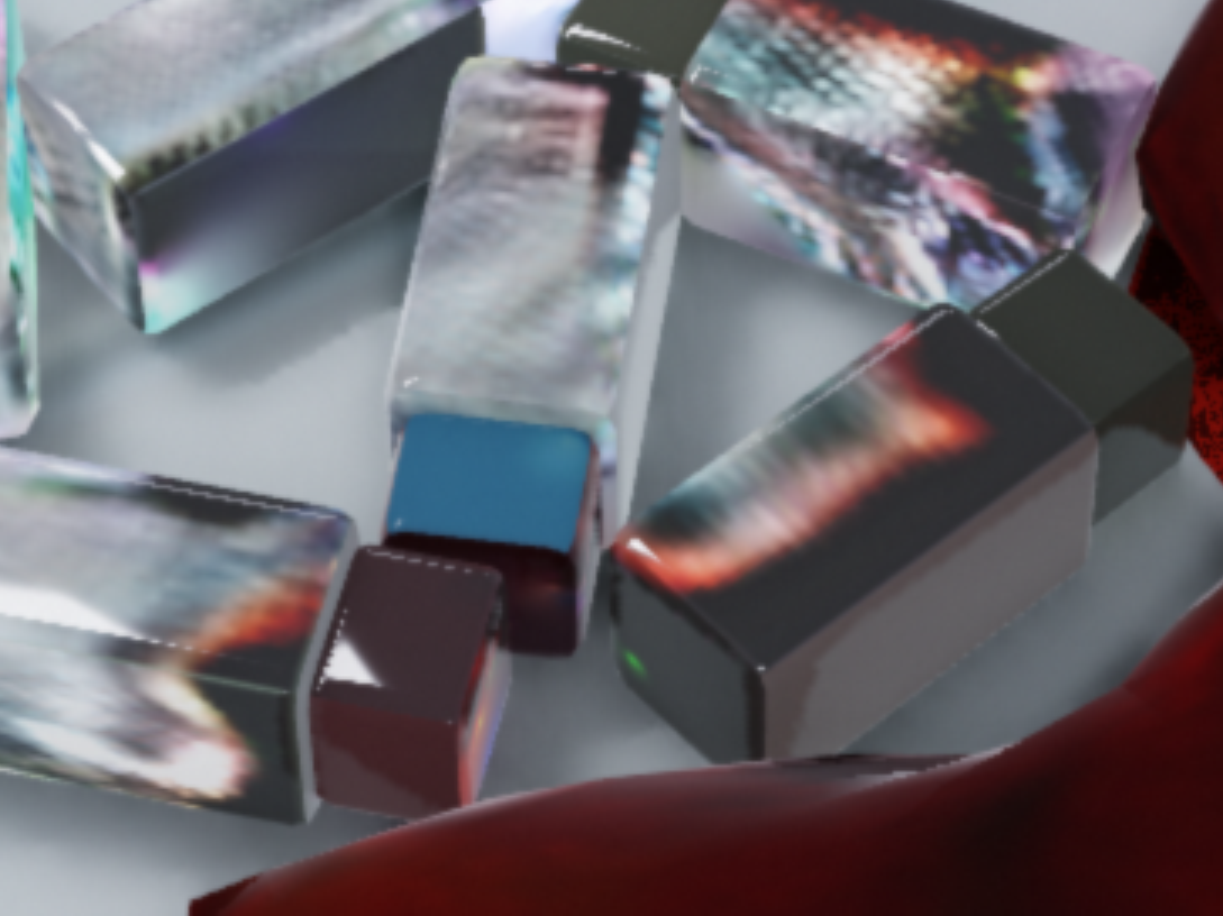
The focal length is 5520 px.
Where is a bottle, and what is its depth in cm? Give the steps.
Position in the image: (833, 617)
Edges: (645, 703), (1158, 318)
Size in the image = √((1158 − 645)² + (703 − 318)²) = 641 px
Physical size ≈ 10.1 cm
Depth = focal length × physical size / size in the image = 5520 × 10.1 / 641 = 87.0 cm
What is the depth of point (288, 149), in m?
0.903
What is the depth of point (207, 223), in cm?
90.2
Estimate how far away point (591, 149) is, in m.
0.891
